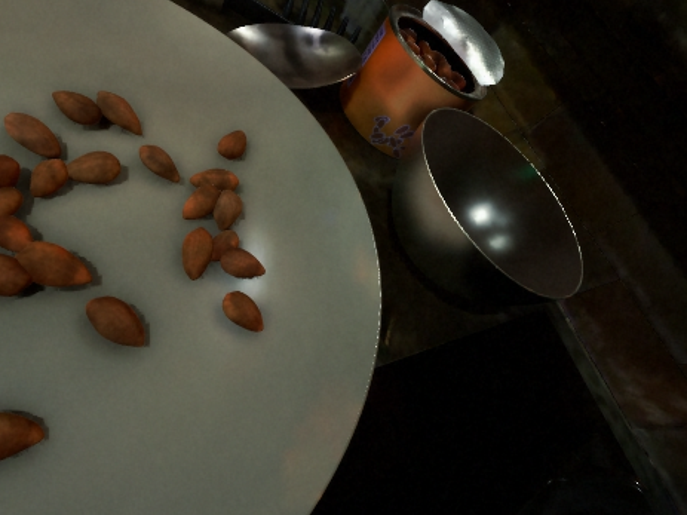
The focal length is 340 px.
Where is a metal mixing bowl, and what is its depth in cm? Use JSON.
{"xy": [466, 181], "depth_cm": 24.4}
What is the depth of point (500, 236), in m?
0.238
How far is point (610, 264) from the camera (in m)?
0.253
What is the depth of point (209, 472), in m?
0.102
